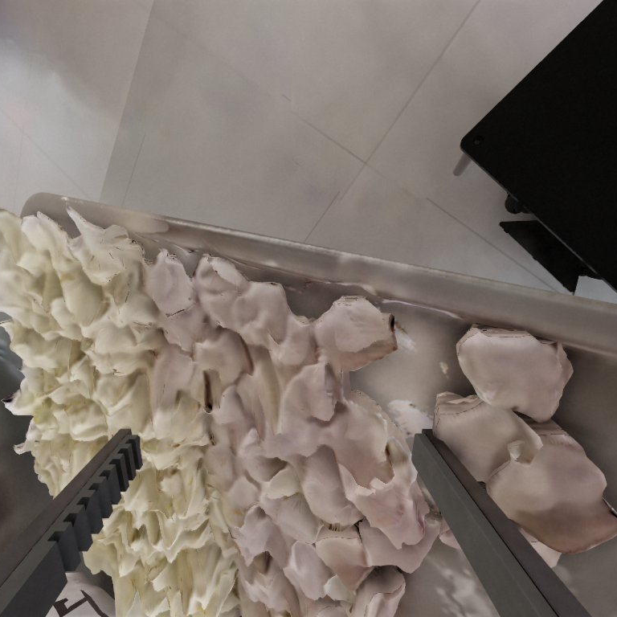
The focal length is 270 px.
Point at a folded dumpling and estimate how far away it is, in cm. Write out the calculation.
Location: (508, 379)
Opposite edges: (497, 407), (524, 330)
Size in pixels = sqrt((524 - 497)^2 + (407 - 330)^2) = 82 px
Physical size ≈ 2.3 cm
Distance from the camera = focal length * physical size / size in pixels = 270 * 2.3 / 82 = 7.6 cm
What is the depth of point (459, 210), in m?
0.689
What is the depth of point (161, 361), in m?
0.141
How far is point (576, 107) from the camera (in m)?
0.344
